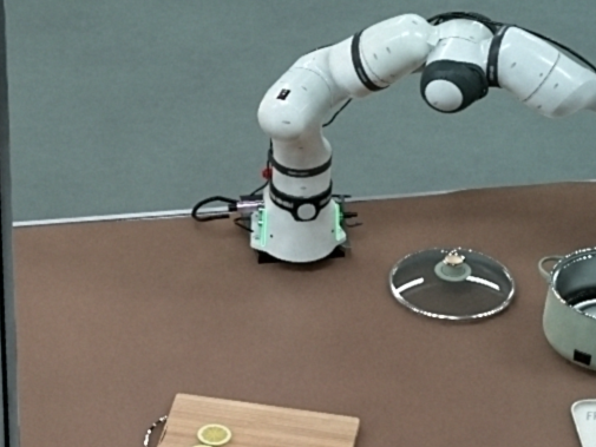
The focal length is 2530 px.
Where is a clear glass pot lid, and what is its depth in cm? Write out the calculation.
Location: (480, 282)
Opposite edges: (388, 284), (515, 284)
Size in the image = 515 - 388 = 127 px
Physical size ~ 24.4 cm
Distance from the camera = focal length * physical size / size in the image = 2530 * 24.4 / 127 = 486.1 cm
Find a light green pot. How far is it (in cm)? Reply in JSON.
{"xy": [577, 319], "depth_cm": 458.7}
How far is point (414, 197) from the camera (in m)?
5.131
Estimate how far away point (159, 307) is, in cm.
481.3
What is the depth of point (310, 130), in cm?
468.9
